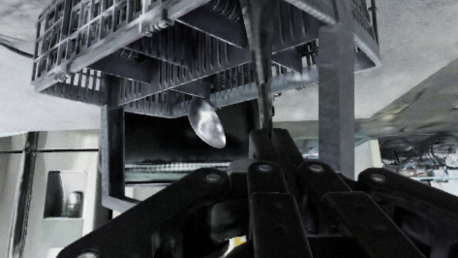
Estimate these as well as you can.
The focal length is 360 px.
delta to the grey cutlery basket at <192, 30> (gripper frame): left 39 mm, then up 43 mm, then forward 118 mm
the black power cord at <11, 48> L/R of the gripper: left
the black power cord at <11, 48> approach-axis distance ahead of gripper: 304 mm
required lateral move for the spoon at <205, 122>: left
the spoon at <205, 122> along-axis offset from fingertips: 163 mm
